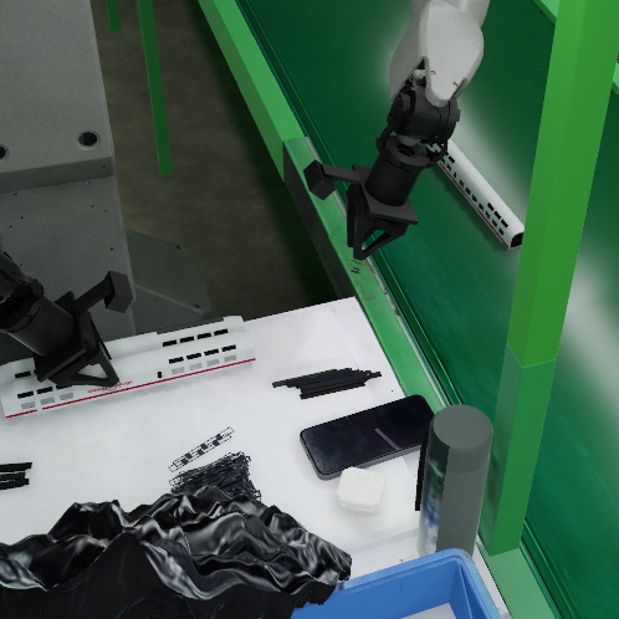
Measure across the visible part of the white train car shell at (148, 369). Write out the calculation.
True size ≈ 30.2 cm
Endpoints: (1, 403), (254, 346)
Size in the image = √((254 − 1)² + (403 − 346)²) = 259 px
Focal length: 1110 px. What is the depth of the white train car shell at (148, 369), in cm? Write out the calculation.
Distance from the camera = focal length × true size / size in the image = 1110 × 30.2 / 259 = 129.4 cm
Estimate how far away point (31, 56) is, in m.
1.43
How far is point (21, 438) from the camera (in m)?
1.32
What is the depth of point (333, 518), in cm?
127.9
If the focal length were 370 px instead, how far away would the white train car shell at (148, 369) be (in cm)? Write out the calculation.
Distance from the camera = focal length × true size / size in the image = 370 × 30.2 / 259 = 43.1 cm
